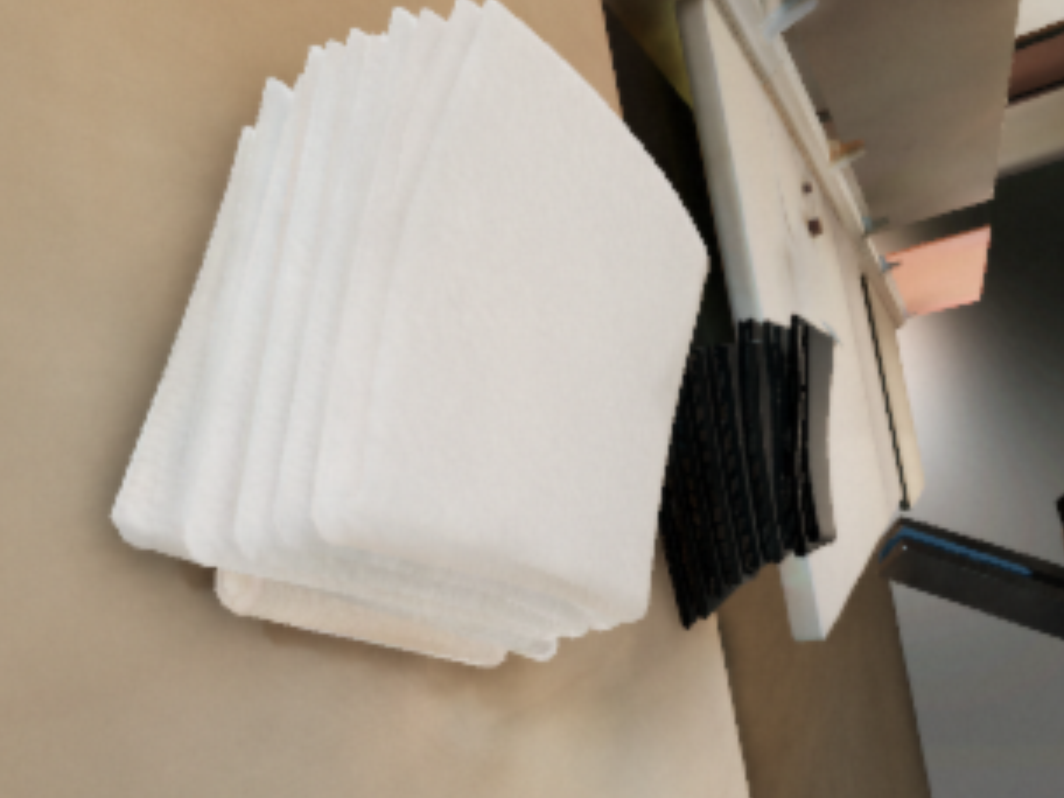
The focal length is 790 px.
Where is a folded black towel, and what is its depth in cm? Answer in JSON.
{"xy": [740, 565], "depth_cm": 50.3}
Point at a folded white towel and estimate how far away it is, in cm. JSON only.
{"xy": [516, 411], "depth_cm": 21.5}
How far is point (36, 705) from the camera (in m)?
0.172
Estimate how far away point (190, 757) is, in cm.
20.2
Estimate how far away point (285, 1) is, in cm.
28.5
